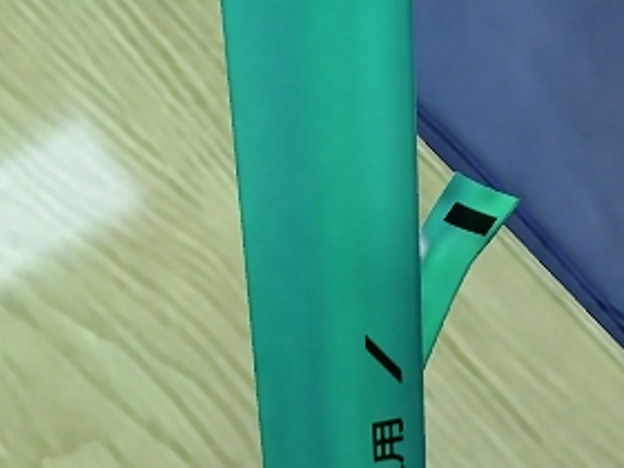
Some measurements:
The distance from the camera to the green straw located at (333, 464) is 9.6 cm.
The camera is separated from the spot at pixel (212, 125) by 46.8 cm.
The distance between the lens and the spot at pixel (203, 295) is 42.8 cm.
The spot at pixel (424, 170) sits 45.6 cm from the camera.
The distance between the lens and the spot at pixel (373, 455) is 9.6 cm.
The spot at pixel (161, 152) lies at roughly 46.2 cm from the camera.
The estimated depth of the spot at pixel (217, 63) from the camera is 48.5 cm.
